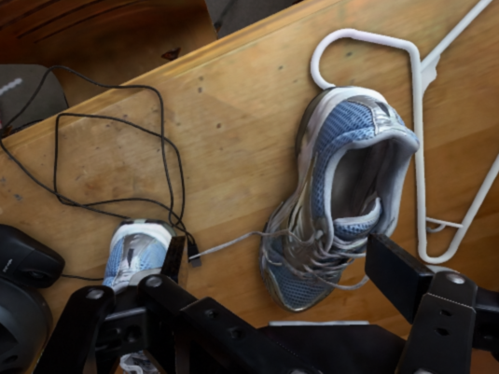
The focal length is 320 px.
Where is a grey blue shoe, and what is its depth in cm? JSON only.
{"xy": [347, 124], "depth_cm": 26.2}
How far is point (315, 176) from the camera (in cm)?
27.9
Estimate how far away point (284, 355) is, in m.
0.071
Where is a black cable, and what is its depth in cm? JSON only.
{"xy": [191, 252], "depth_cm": 39.4}
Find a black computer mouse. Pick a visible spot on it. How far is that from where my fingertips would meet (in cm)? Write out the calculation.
Where the fingertips would meet: at (270, 241), depth ≈ 16.6 cm
Black computer mouse: at (13, 253), depth ≈ 37.6 cm
Ahead = object depth − fingertip depth = 37.6 − 16.6 = 21.0 cm
Right of the fingertips ≈ -26.4 cm
Down from the fingertips ≈ 6.0 cm
Total distance = √(ahead² + right² + down²) = √(21.0² + (-26.4)² + 6.0²) = 34.3 cm
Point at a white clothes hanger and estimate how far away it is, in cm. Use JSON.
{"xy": [424, 72], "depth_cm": 31.5}
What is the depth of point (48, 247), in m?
0.404
